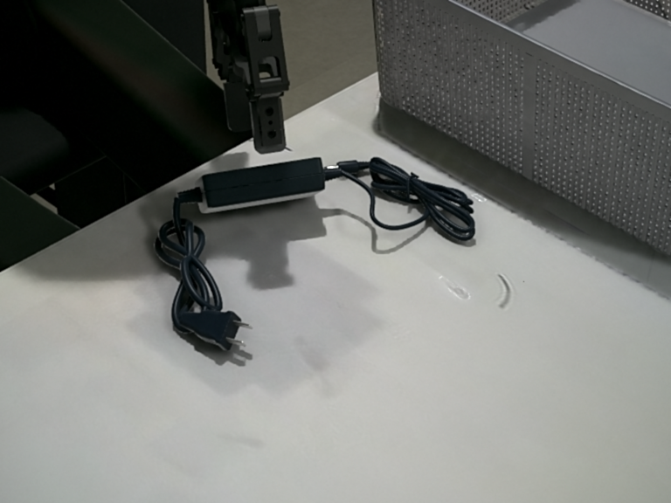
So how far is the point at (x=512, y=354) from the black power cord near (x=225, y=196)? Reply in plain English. The vector from the point at (x=512, y=354) to the black power cord near (x=225, y=196) has a length of 0.24 metres.
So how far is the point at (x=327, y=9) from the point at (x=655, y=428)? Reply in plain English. The vector from the point at (x=327, y=9) to the point at (x=655, y=428) has a length of 1.97 metres.
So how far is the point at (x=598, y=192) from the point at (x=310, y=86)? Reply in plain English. The vector from the point at (x=598, y=192) to the point at (x=310, y=86) has a length of 1.57 metres.
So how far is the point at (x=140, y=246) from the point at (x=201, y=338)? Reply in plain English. The vector from the point at (x=140, y=246) to the point at (x=201, y=338) has a length of 0.12 metres.
